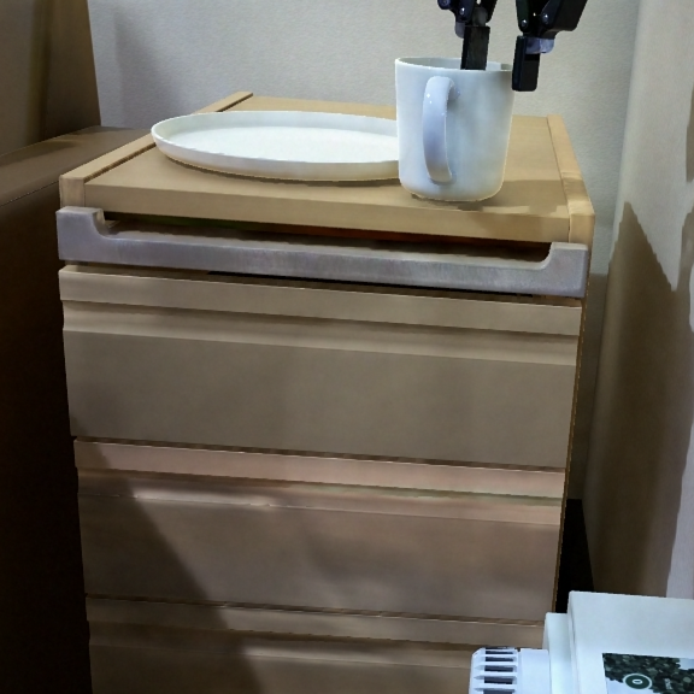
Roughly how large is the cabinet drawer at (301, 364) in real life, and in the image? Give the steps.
True span ≈ 38.5 cm
Edge pixels: (64, 349), (574, 382)
Span in the image = √((574 − 64)² + (382 − 349)²) = 511 px
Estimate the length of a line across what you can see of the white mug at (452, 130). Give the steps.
True span ≈ 8.4 cm
Edge pixels: (397, 130), (510, 130)
Span in the image = 510 − 397 = 113 px
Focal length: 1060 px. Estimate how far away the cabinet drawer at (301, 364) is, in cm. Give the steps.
Distance = focal length × true span / span in the image = 1060 × 38.5 / 511 = 79.9 cm
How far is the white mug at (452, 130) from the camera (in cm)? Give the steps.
Distance = focal length × true span / span in the image = 1060 × 8.4 / 113 = 78.8 cm
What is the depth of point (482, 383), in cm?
80.6
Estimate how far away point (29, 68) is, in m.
1.154
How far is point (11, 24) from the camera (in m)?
1.155
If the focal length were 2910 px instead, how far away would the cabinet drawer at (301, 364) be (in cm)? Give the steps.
Distance = focal length × true span / span in the image = 2910 × 38.5 / 511 = 219.2 cm
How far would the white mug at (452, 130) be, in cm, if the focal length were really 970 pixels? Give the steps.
Distance = focal length × true span / span in the image = 970 × 8.4 / 113 = 72.1 cm
